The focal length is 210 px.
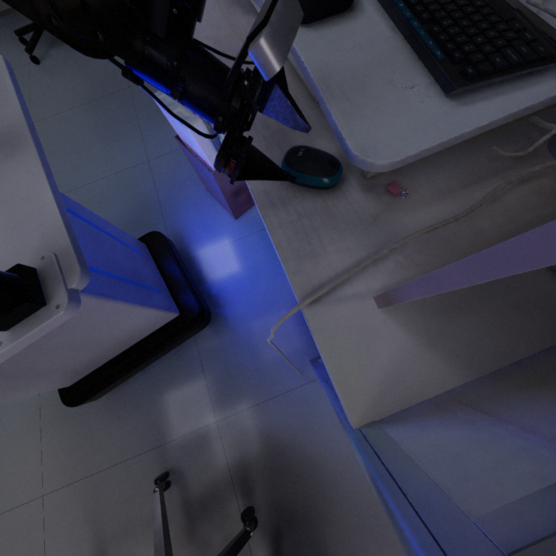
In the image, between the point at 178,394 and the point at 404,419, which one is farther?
the point at 178,394

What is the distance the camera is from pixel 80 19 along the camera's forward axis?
151 mm

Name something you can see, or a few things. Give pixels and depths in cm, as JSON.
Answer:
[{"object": "mouse", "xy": [308, 173], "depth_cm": 29.2}, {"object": "white monitor riser", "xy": [377, 76], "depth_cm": 29.3}]

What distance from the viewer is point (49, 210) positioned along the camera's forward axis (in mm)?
327

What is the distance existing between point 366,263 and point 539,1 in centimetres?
48.7

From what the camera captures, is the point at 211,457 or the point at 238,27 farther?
the point at 211,457

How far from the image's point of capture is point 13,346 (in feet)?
0.892

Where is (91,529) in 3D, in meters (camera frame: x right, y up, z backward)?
(-0.757, -1.022, -0.834)

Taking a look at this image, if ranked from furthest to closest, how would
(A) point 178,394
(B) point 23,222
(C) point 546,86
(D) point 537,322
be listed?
(A) point 178,394, (B) point 23,222, (C) point 546,86, (D) point 537,322

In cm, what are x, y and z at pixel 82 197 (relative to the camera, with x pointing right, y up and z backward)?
(-126.6, 52.2, -132.8)

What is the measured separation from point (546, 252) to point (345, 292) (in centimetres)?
18.8

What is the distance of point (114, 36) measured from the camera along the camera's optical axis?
0.167m

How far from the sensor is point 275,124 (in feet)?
1.199

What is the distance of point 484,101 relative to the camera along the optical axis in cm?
26.3

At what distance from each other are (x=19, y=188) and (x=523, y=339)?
2.485 ft

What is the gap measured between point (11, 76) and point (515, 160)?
3.202 feet

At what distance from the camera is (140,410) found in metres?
0.943

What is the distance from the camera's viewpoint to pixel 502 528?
0.307ft
